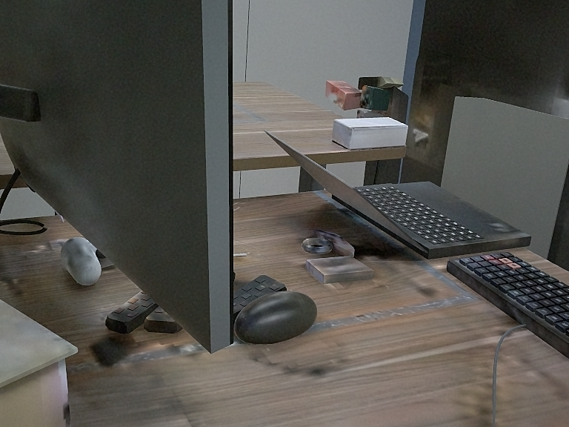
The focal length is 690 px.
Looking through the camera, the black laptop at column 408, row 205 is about 49.4 inches away.
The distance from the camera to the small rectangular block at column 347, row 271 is 38.6 inches.
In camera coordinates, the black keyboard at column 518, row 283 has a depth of 37.8 inches.
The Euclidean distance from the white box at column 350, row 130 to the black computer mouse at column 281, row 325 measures 25.4 inches.
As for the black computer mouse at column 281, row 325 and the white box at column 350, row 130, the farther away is the white box.
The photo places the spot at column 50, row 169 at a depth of 30.6 inches.
